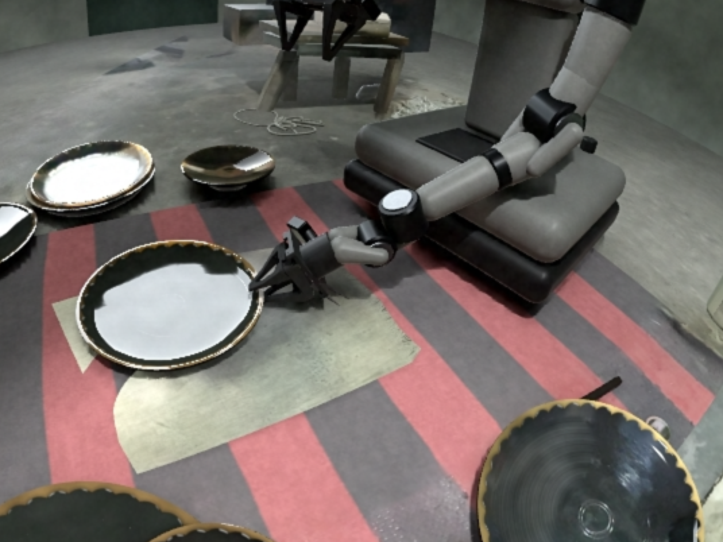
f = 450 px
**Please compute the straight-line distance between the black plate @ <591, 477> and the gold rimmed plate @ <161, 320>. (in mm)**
654 millimetres

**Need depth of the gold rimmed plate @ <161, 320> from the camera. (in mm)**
630 millimetres

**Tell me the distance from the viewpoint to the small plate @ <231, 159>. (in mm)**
1025 millimetres

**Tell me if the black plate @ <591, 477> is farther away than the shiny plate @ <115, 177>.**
nope

